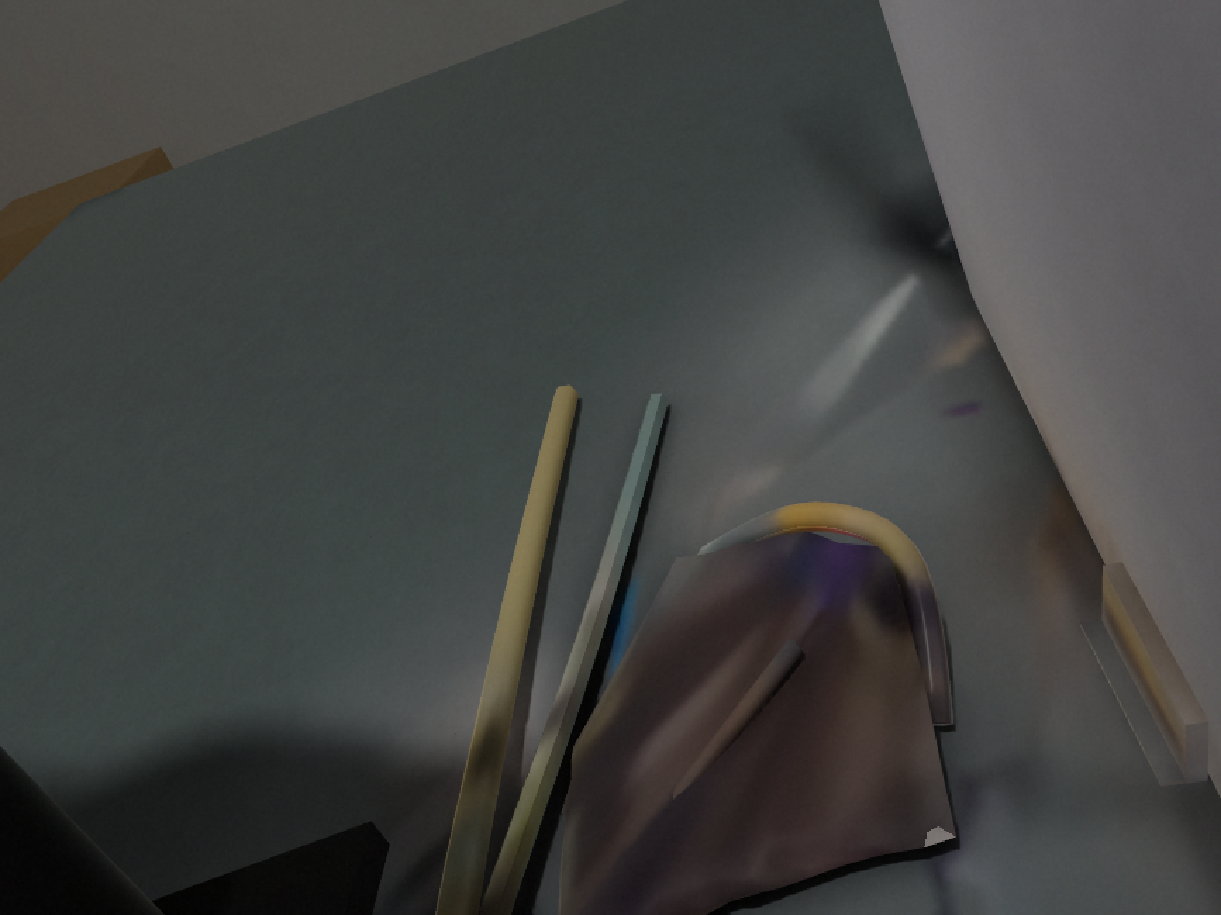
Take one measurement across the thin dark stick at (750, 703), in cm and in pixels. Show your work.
True size ≈ 5.3 cm
Endpoints: (685, 789), (796, 644)
Size in pixels = √((796 - 685)² + (789 - 644)²) = 183 px
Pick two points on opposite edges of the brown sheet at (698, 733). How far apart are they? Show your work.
True size ≈ 10.6 cm
Endpoints: (572, 760), (925, 687)
Size in pixels = √((925 - 572)² + (760 - 687)²) = 360 px
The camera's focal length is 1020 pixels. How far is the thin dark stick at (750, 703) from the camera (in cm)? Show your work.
Depth = focal length · true size / size in pixels = 1020 · 5.3 / 183 = 29.5 cm
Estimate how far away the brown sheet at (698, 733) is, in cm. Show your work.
Depth = focal length · true size / size in pixels = 1020 · 10.6 / 360 = 30.0 cm
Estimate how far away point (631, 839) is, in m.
0.277
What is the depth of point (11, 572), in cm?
56.1
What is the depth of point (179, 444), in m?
0.616
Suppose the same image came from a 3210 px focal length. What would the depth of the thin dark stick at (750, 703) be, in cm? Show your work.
Depth = focal length · true size / size in pixels = 3210 · 5.3 / 183 = 93.0 cm
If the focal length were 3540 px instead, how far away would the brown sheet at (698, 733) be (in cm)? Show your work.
Depth = focal length · true size / size in pixels = 3540 · 10.6 / 360 = 104.2 cm
